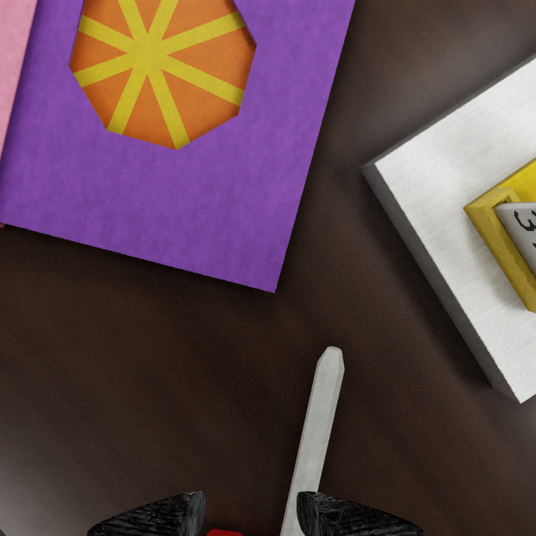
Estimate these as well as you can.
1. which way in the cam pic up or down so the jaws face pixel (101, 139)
up
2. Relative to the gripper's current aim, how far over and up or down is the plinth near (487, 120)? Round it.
right: 0.09 m / up: 0.13 m
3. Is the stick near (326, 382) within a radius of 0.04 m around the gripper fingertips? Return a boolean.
false
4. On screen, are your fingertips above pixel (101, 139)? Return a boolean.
false
